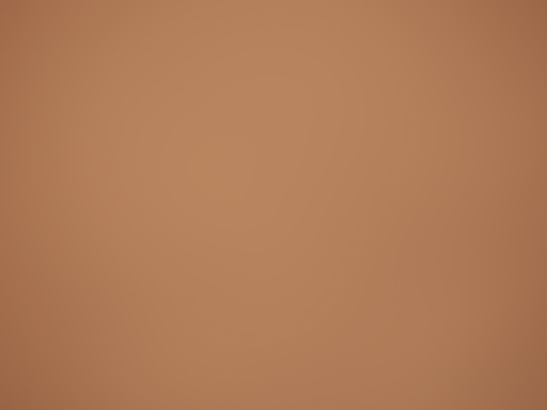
1. the spot at pixel <331, 256> further than 500 millimeters from cam
yes
2. For this image, determine the depth of the spot at pixel <275, 267>.
about 849 millimeters
3. I'd like to know how much farther the spot at pixel <154, 330> is than the spot at pixel <45, 53> from where the camera is.
about 125 millimeters
4. Find the distance between the spot at pixel <427, 66> and the camera.
about 825 millimeters
5. What depth would a depth sensor at the camera report for the spot at pixel <362, 399>?
about 949 millimeters
6. Could you tell me how far apart the spot at pixel <45, 53> and the spot at pixel <362, 399> really are?
about 342 millimeters
7. Distance of the spot at pixel <323, 313> from the lens?
about 889 millimeters
